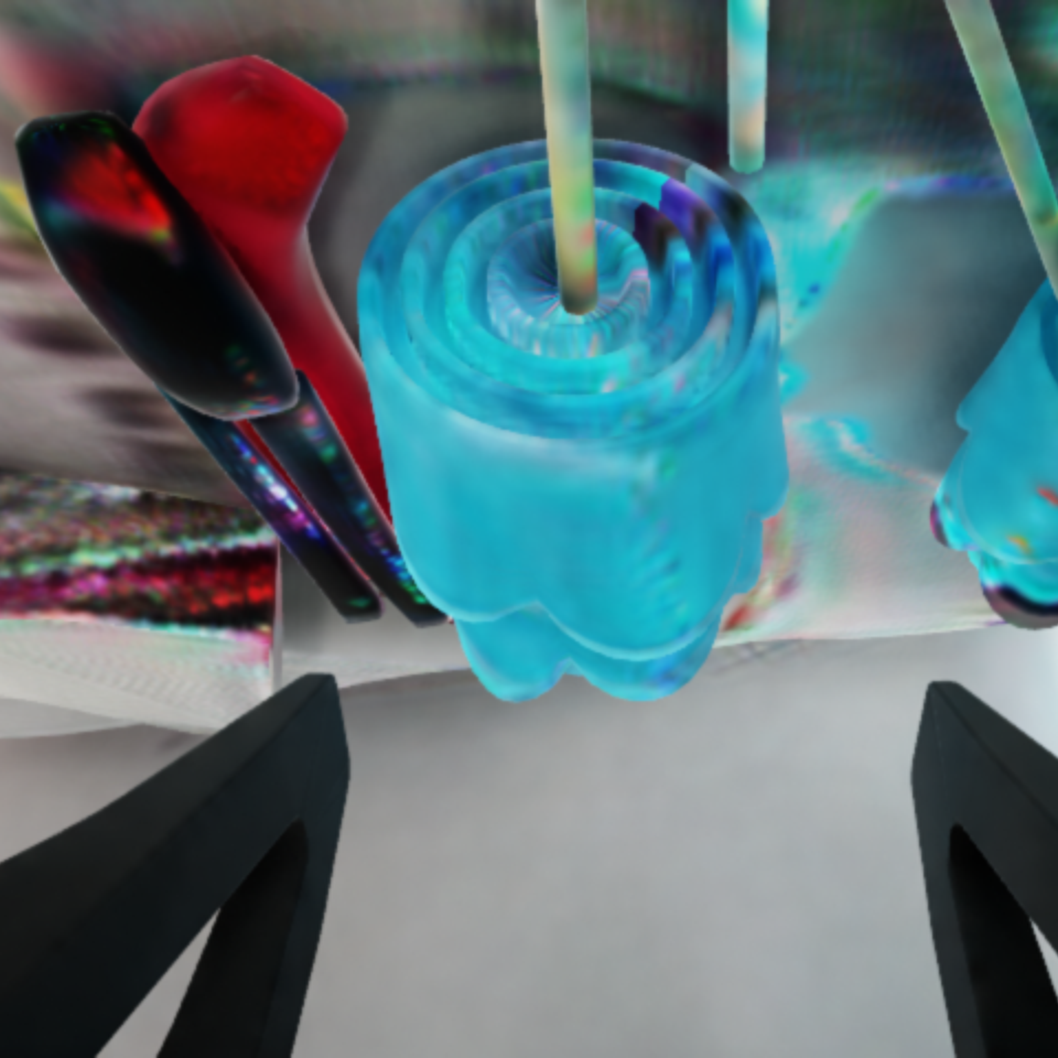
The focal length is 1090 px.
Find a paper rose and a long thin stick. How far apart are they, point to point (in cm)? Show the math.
Paper rose: at (607, 556), depth ≈ 11.9 cm
Long thin stick: at (748, 122), depth ≈ 12.2 cm
Gap in the image plane ≈ 5.1 cm
Depth gap = 12.2 - 11.9 = 0.3 cm
Straight-line distance = √(gap in the image plane² + depth gap²) = √(5.1² + 0.3²) = 5.1 cm
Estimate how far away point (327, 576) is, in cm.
18.9
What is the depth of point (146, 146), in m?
0.12
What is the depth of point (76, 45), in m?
0.12
